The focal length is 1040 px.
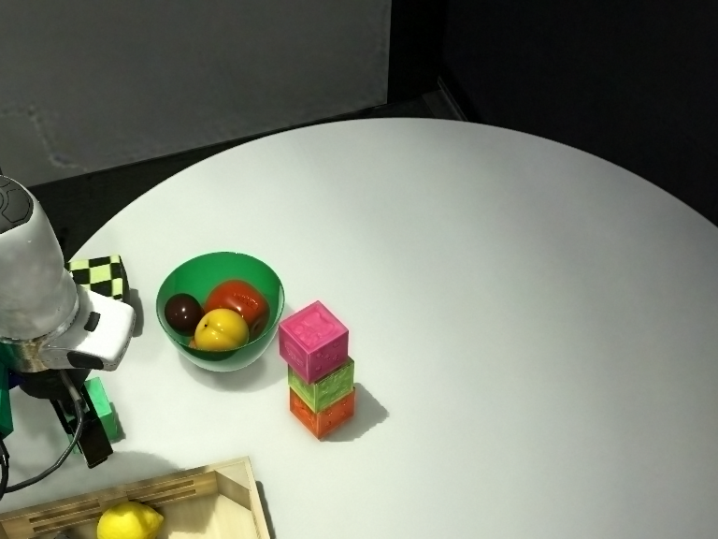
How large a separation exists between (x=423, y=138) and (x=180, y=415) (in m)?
0.58

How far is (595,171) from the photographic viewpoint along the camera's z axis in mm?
1503

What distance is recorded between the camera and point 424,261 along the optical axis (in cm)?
138.3

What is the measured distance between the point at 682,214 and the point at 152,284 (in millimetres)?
726

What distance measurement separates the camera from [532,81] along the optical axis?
2209mm

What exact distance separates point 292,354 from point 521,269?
0.40 meters

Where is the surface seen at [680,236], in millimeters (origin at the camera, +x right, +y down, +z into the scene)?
(433, -45, 1423)

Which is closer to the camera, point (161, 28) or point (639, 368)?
point (639, 368)

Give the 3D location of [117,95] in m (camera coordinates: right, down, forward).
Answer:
(-0.561, -0.403, 2.397)

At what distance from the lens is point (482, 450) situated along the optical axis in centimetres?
119.5

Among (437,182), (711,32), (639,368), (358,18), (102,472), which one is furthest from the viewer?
(358,18)

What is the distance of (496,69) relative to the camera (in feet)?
7.77

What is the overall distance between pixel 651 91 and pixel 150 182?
4.099ft

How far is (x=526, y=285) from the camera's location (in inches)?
53.51

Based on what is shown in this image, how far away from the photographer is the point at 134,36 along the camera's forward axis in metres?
2.30

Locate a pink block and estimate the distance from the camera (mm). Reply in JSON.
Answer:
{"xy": [314, 356], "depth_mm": 1090}

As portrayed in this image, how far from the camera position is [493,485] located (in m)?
1.17

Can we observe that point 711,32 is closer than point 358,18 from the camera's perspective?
Yes

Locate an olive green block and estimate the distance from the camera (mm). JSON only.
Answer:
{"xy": [323, 392], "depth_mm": 1138}
